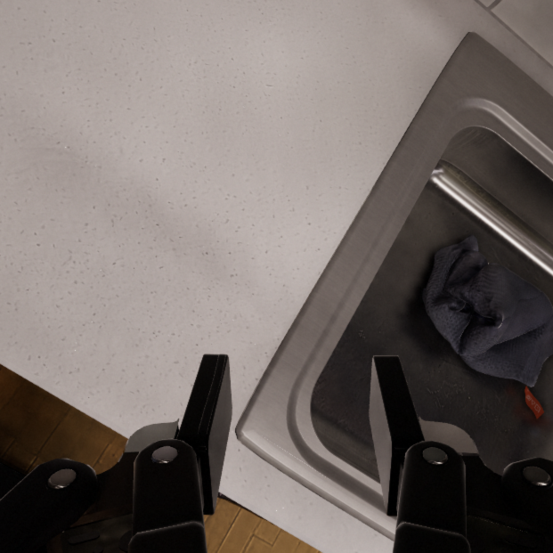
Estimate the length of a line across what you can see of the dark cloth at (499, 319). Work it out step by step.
Real span ≈ 14.3 cm
Endpoints: (464, 363), (530, 282)
Apparent span = √((530 − 464)² + (363 − 282)²) = 104 px
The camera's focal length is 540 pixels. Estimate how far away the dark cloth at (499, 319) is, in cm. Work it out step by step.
Depth = focal length × real span / apparent span = 540 × 14.3 / 104 = 74.2 cm
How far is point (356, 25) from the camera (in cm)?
60.3
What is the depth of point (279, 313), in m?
0.518
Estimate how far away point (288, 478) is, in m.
0.495
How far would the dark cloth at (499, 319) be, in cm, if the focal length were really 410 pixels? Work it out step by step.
Depth = focal length × real span / apparent span = 410 × 14.3 / 104 = 56.4 cm
